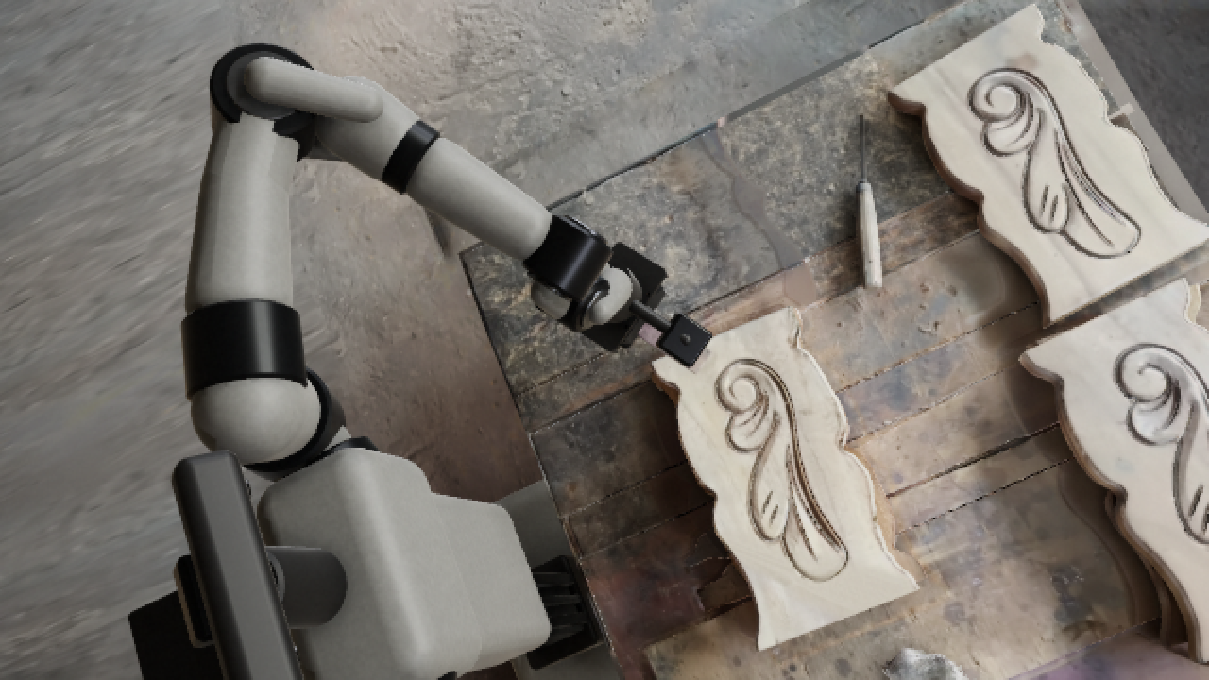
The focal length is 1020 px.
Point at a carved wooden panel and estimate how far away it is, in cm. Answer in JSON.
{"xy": [1056, 210], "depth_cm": 111.3}
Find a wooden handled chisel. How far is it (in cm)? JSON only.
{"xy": [862, 206], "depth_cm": 117.8}
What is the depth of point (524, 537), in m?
1.857
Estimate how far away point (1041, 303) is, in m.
1.117
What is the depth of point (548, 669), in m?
1.793
